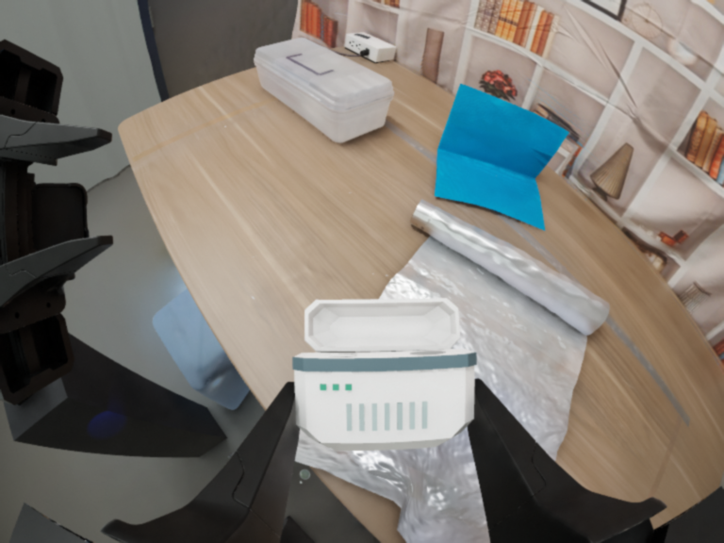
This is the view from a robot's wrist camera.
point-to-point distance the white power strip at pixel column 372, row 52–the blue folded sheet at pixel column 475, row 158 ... 17.8 inches.
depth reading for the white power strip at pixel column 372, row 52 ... 29.8 inches.
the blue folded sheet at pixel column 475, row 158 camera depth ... 23.4 inches.
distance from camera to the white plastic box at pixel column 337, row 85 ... 19.3 inches.
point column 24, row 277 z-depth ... 3.4 inches.
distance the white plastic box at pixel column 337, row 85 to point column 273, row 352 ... 16.9 inches.
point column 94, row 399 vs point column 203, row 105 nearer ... Point column 94, row 399.
